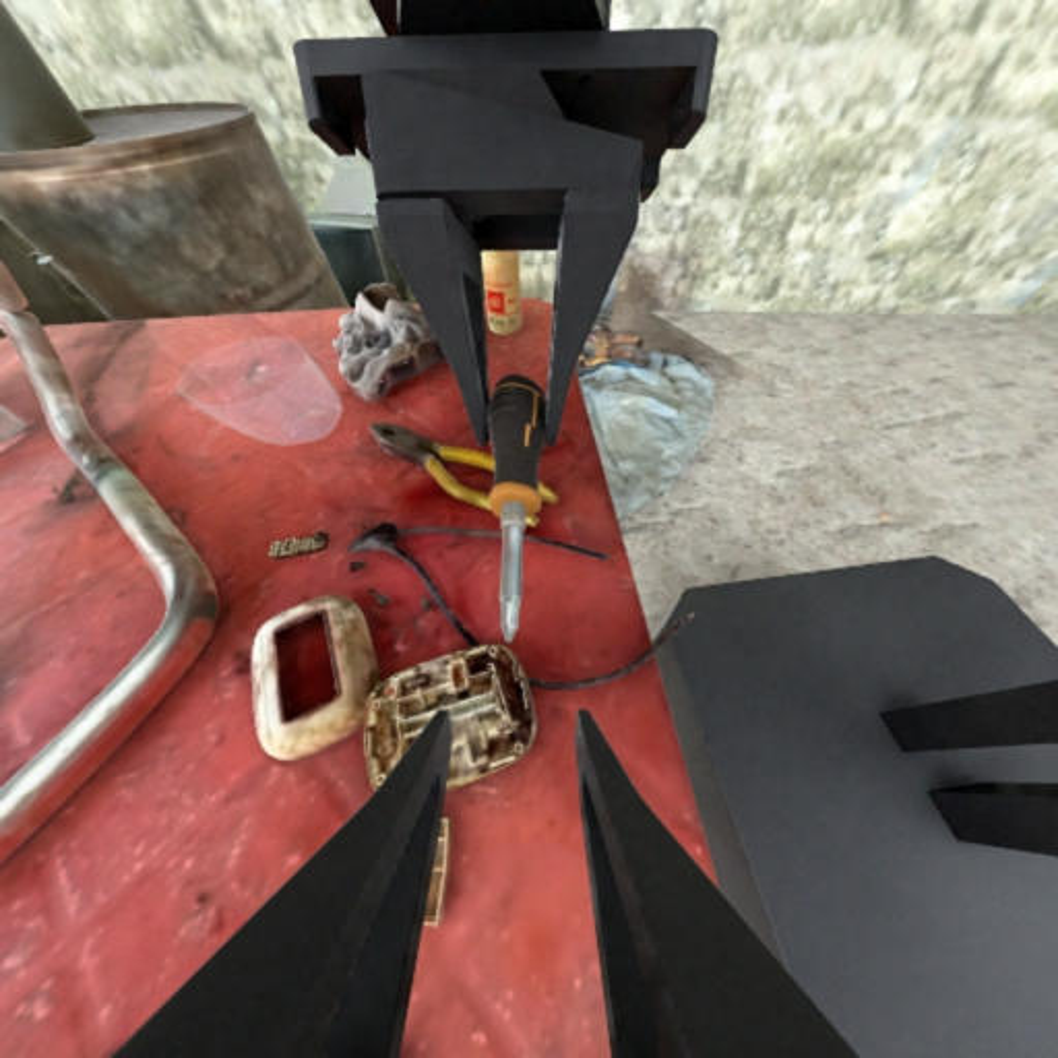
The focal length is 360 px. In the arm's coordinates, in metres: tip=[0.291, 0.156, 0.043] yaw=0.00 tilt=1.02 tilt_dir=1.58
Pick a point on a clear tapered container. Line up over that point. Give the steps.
Clear tapered container: pixel (251, 401)
Going straight down, the gripper lands at: (524, 744)
Error right in the picture ≈ -0.192 m
Error up in the picture ≈ 0.206 m
Picture right, in the arm's axes = (cos(yaw), sin(yaw)) = (cos(0.00), sin(0.00)) = (1.000, 0.000)
Picture up, in the arm's axes = (-sin(yaw), cos(yaw)) = (0.000, 1.000)
Move = error right · picture right + error up · picture up = -0.192 · (1.000, 0.000) + 0.206 · (0.000, 1.000) = (-0.192, 0.206) m
Target = tip + move = (0.291, 0.156) + (-0.192, 0.206) = (0.099, 0.362) m
Length of the move = √((-0.192)² + 0.206²) = 0.282 m
Already lined up (within 0.02 m)? 0.282 ≥ 0.02, so no
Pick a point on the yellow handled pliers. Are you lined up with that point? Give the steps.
Yellow handled pliers: pixel (430, 451)
Going straight down, the gripper lands at: (524, 744)
Error right in the picture ≈ -0.078 m
Error up in the picture ≈ 0.208 m
Picture right, in the arm's axes = (cos(yaw), sin(yaw)) = (cos(0.00), sin(0.00)) = (1.000, 0.000)
Picture up, in the arm's axes = (-sin(yaw), cos(yaw)) = (0.000, 1.000)
Move = error right · picture right + error up · picture up = -0.078 · (1.000, 0.000) + 0.208 · (0.000, 1.000) = (-0.078, 0.208) m
Target = tip + move = (0.291, 0.156) + (-0.078, 0.208) = (0.213, 0.364) m
Length of the move = √((-0.078)² + 0.208²) = 0.222 m
Lined up (within 0.02 m)? 0.222 ≥ 0.02, so no
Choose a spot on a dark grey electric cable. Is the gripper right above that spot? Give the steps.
Dark grey electric cable: pixel (377, 540)
Going straight down, the gripper lands at: (524, 744)
Error right in the picture ≈ -0.104 m
Error up in the picture ≈ 0.124 m
Picture right, in the arm's axes = (cos(yaw), sin(yaw)) = (cos(0.00), sin(0.00)) = (1.000, 0.000)
Picture up, in the arm's axes = (-sin(yaw), cos(yaw)) = (0.000, 1.000)
Move = error right · picture right + error up · picture up = -0.104 · (1.000, 0.000) + 0.124 · (0.000, 1.000) = (-0.104, 0.124) m
Target = tip + move = (0.291, 0.156) + (-0.104, 0.124) = (0.187, 0.280) m
Length of the move = √((-0.104)² + 0.124²) = 0.162 m
Lined up (within 0.02 m)? 0.162 ≥ 0.02, so no
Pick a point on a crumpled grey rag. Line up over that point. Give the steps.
Crumpled grey rag: pixel (387, 358)
Going straight down, the gripper lands at: (524, 744)
Error right in the picture ≈ -0.129 m
Error up in the picture ≈ 0.311 m
Picture right, in the arm's axes = (cos(yaw), sin(yaw)) = (cos(0.00), sin(0.00)) = (1.000, 0.000)
Picture up, in the arm's axes = (-sin(yaw), cos(yaw)) = (0.000, 1.000)
Move = error right · picture right + error up · picture up = -0.129 · (1.000, 0.000) + 0.311 · (0.000, 1.000) = (-0.129, 0.311) m
Target = tip + move = (0.291, 0.156) + (-0.129, 0.311) = (0.162, 0.467) m
Length of the move = √((-0.129)² + 0.311²) = 0.337 m
Already lined up (within 0.02 m)? 0.337 ≥ 0.02, so no
